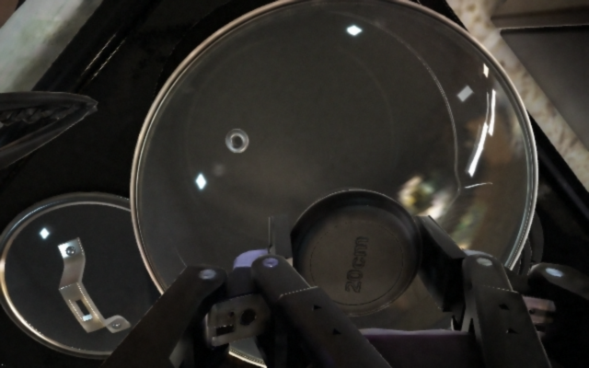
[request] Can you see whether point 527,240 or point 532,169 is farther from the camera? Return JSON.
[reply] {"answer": "point 527,240"}
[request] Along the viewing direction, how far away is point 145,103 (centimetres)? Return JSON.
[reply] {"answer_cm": 31.9}
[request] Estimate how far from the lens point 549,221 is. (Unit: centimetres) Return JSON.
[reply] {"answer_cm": 41.2}
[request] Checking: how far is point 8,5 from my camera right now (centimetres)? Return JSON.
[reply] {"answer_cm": 104.9}
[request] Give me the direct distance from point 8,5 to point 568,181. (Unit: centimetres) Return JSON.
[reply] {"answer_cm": 133.3}
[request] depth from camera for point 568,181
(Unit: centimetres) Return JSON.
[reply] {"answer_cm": 39.2}
